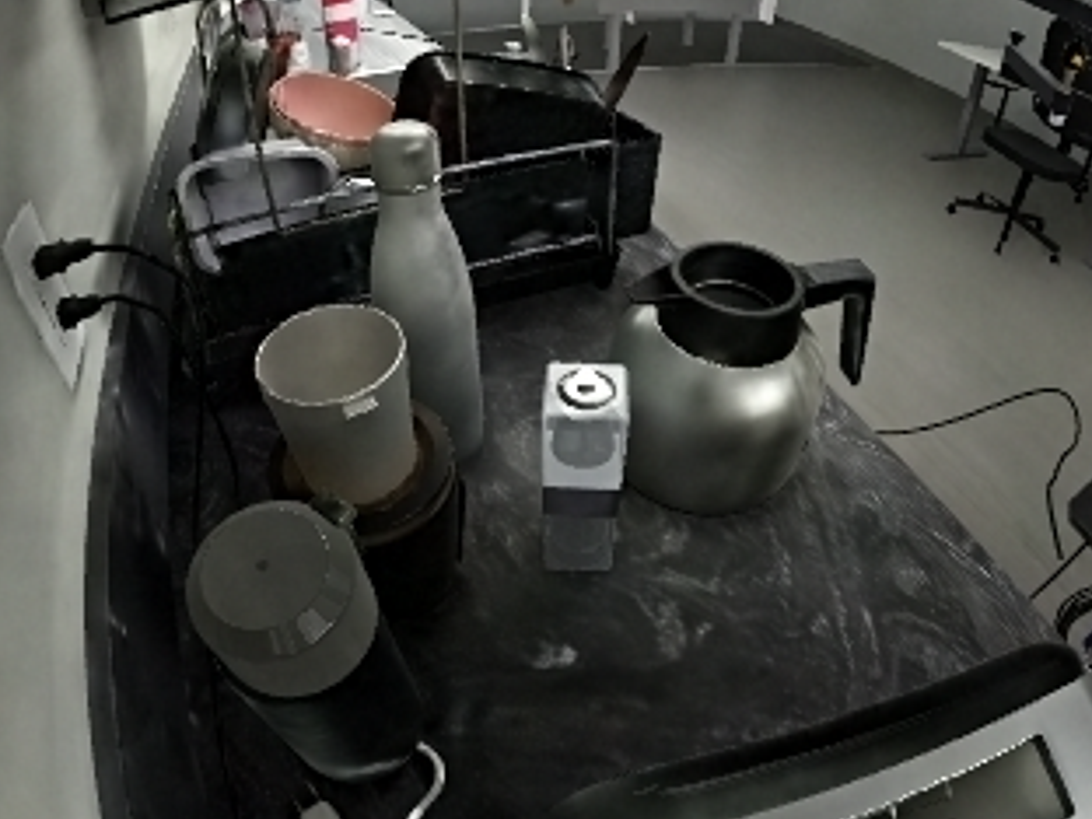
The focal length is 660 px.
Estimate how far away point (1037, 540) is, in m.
1.513
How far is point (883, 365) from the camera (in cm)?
200.6
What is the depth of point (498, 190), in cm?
55.3
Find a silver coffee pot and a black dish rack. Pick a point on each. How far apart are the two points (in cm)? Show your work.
Silver coffee pot: pixel (715, 372), depth ≈ 42.1 cm
Black dish rack: pixel (306, 257), depth ≈ 50.0 cm
Gap across the image ≈ 33.1 cm
Depth gap = 50.0 − 42.1 = 7.9 cm
Straight-line distance = √(gap across the image² + depth gap²) = √(33.1² + 7.9²) = 34.0 cm
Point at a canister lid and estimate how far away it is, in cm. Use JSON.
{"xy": [260, 596], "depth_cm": 23.2}
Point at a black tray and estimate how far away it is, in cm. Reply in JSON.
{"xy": [498, 120], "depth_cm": 51.5}
